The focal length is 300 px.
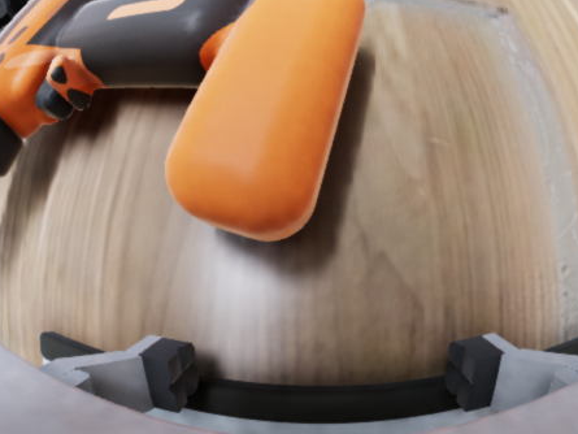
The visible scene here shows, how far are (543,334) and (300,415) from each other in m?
0.098

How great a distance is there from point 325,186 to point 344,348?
0.187 ft

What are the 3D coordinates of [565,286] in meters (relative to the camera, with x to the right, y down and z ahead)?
(0.114, 0.034, 0.084)

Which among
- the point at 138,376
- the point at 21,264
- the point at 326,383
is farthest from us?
the point at 21,264

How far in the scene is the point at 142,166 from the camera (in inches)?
4.52

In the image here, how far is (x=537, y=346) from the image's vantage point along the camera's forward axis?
81 mm

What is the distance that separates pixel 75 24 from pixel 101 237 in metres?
0.097

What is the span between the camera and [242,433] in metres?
0.081

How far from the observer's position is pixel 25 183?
0.404 ft

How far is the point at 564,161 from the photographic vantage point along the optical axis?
0.095 m

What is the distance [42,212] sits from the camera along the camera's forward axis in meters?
0.117

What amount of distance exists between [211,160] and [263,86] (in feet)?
0.076

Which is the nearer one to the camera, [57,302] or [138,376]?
[138,376]

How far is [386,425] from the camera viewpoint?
0.076 meters

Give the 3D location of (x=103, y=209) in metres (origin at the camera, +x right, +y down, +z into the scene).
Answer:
(-0.081, -0.001, 0.113)

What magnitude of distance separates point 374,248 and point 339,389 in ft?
0.160

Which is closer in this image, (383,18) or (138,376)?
(138,376)

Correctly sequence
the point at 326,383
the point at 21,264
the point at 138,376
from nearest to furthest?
1. the point at 138,376
2. the point at 326,383
3. the point at 21,264

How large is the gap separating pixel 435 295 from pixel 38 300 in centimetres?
17.6

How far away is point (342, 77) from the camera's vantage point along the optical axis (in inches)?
3.13

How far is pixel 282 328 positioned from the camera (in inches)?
3.76

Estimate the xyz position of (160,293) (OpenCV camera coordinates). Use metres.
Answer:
(-0.048, 0.029, 0.102)
